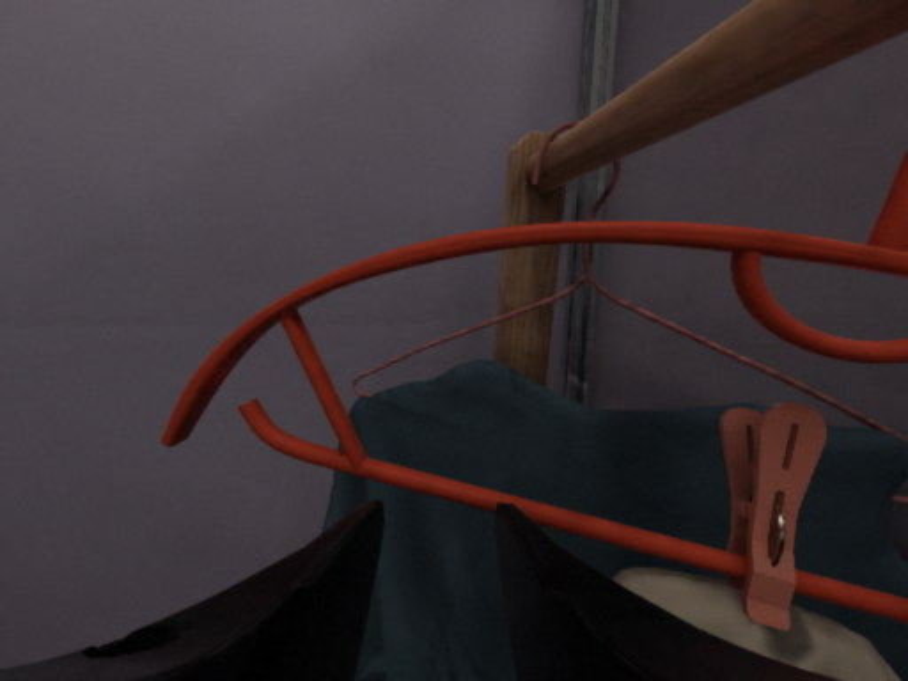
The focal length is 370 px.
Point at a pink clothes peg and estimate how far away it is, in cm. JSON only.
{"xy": [772, 580], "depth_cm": 10.6}
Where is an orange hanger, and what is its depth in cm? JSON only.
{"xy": [747, 245], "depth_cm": 9.1}
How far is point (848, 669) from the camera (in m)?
0.10
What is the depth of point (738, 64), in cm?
12.3
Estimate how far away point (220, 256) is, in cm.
44.5
